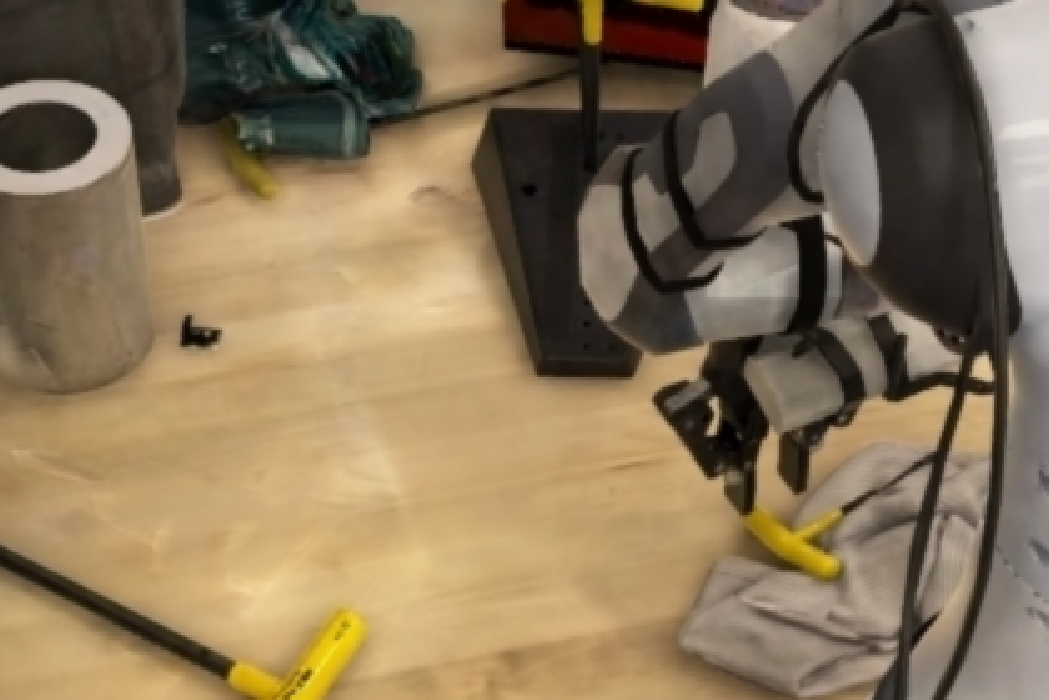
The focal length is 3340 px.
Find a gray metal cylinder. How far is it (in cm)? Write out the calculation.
Position in the image: (26, 181)
Opposite edges: (37, 80), (74, 394)
Size in the image = sqrt((74 - 37)^2 + (394 - 80)^2) = 316 px
Actual size: about 18.2 cm
Depth = focal length * actual size / size in the image = 3340 * 18.2 / 316 = 192.4 cm
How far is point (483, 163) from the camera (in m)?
2.077
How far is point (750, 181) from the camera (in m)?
1.411
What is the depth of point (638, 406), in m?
1.956
